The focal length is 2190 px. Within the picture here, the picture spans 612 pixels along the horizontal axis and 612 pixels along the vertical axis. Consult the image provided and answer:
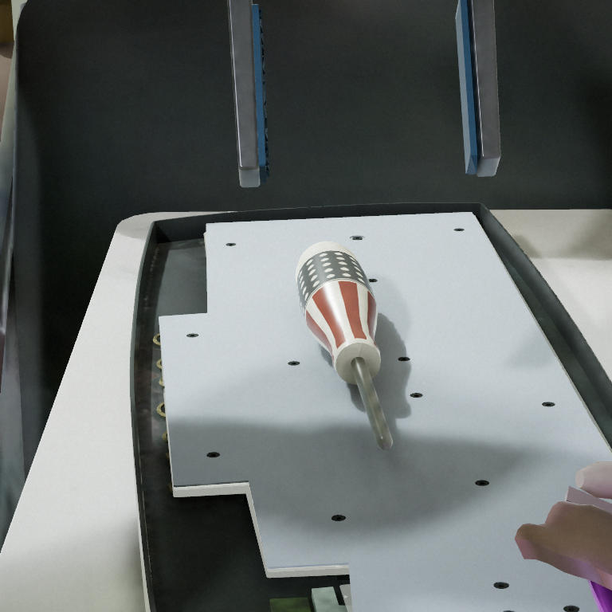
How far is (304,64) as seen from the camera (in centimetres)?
113.7

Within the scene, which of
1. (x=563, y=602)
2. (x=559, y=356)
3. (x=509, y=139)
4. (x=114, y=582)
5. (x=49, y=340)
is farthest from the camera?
(x=49, y=340)

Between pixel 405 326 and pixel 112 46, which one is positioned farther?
pixel 112 46

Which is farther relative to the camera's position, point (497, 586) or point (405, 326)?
point (405, 326)

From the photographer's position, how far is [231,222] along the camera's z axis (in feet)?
3.382

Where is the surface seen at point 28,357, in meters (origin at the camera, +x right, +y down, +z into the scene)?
(-0.154, 0.029, 1.215)

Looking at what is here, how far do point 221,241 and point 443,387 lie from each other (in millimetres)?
207

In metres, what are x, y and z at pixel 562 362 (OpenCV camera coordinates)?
(0.102, 0.023, 0.872)

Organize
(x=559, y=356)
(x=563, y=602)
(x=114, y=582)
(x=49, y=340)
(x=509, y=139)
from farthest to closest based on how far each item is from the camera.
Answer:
(x=49, y=340), (x=509, y=139), (x=559, y=356), (x=114, y=582), (x=563, y=602)

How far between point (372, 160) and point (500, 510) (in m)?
0.449

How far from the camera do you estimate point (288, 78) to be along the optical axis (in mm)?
1141

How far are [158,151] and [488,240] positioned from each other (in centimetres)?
23.8

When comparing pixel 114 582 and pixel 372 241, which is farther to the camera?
pixel 372 241

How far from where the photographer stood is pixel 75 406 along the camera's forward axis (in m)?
0.887

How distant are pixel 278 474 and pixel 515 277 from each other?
0.247 m

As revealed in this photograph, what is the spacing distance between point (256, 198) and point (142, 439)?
1.229 feet

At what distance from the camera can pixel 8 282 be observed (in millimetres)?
1196

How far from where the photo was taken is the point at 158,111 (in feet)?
3.794

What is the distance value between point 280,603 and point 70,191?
535mm

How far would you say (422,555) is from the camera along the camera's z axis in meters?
0.696

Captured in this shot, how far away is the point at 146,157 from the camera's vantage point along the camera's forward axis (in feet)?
3.826

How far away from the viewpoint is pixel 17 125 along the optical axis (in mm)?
1170

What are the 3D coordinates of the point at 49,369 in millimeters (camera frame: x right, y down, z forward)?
(-142, 35, 1216)
